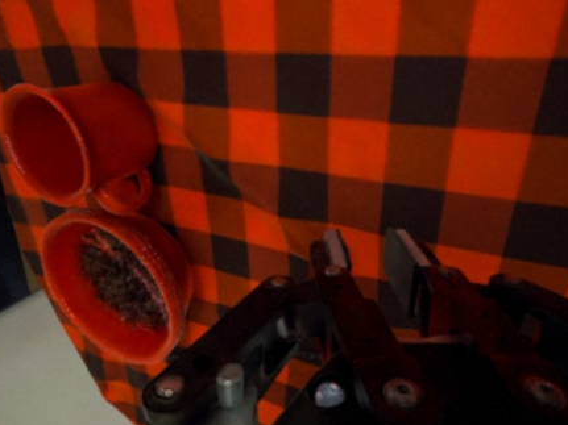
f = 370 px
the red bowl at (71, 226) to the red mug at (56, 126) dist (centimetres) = 9
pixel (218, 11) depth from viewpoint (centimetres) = 27
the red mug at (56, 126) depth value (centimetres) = 32
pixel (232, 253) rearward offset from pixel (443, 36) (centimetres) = 13
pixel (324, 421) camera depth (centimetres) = 7
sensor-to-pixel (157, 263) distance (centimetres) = 30
